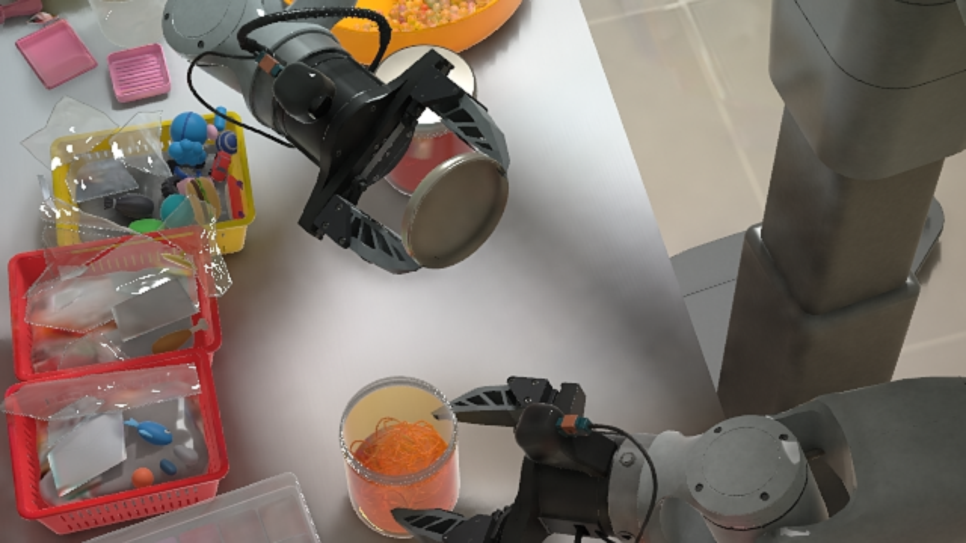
Measured from the camera, the blue toy near (192,131) is 5 ft away.
Ranking the container near (127,319) and the pink tray near (39,49) by depth, the farther comes out as the pink tray.
